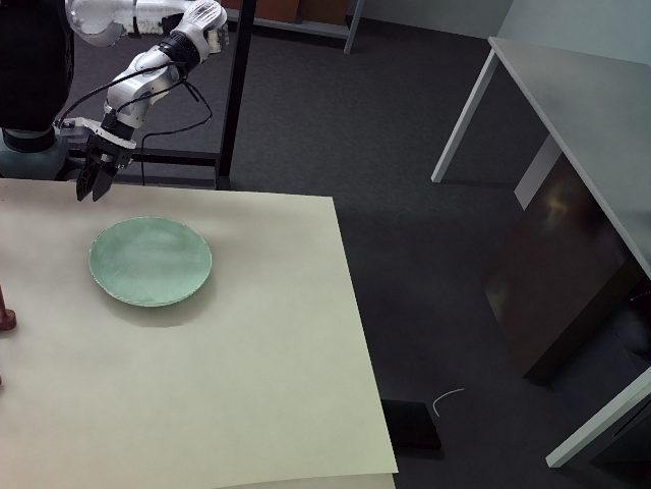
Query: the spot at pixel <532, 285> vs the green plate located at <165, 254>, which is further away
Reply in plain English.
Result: The spot at pixel <532, 285> is further away.
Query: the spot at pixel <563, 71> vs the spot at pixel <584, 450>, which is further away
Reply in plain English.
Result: The spot at pixel <563, 71> is further away.
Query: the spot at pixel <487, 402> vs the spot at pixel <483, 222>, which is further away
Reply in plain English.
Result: The spot at pixel <483, 222> is further away.
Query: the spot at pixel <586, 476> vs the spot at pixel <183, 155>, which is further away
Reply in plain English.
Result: The spot at pixel <183, 155> is further away.
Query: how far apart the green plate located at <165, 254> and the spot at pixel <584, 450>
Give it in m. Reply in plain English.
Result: Estimated: 1.5 m.
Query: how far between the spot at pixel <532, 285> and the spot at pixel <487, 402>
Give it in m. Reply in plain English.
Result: I'd say 0.4 m.
